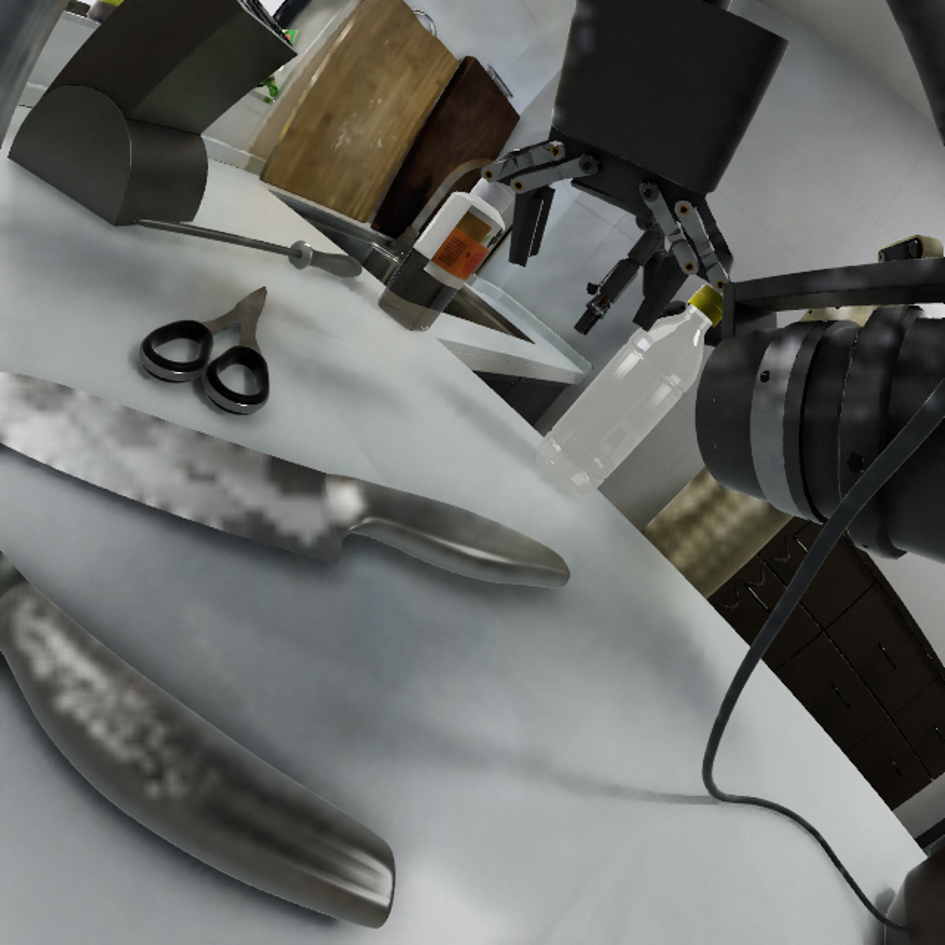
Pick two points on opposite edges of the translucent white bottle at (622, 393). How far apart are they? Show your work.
Physical span ≈ 6.2 cm
Edges: (599, 373), (656, 423)
Span in pixels = sqrt((656 - 599)^2 + (423 - 373)^2) = 76 px
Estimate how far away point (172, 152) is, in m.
0.26
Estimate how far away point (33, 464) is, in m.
0.10
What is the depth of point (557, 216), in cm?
130.9
